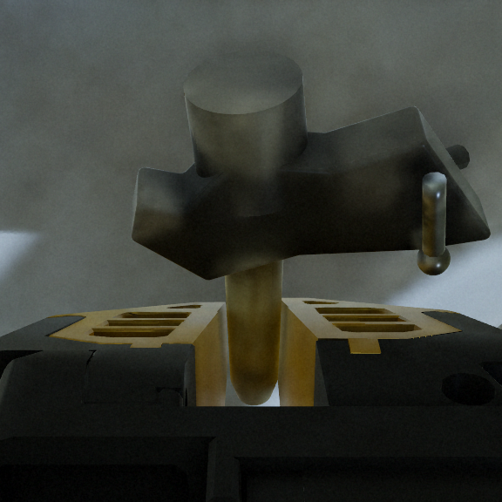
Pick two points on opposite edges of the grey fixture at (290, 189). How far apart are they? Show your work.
Physical size ~ 3.9 cm
Edges: (184, 268), (403, 108)
Size in the image = sqrt((403 - 184)**2 + (268 - 108)**2) = 271 px
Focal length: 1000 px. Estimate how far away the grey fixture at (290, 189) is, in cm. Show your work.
Distance = focal length * physical size / size in the image = 1000 * 3.9 / 271 = 14.4 cm
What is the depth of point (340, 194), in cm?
13.9
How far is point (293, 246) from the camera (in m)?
0.144
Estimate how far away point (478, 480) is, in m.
0.088
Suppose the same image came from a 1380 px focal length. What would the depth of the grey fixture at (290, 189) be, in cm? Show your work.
Distance = focal length * physical size / size in the image = 1380 * 3.9 / 271 = 19.9 cm
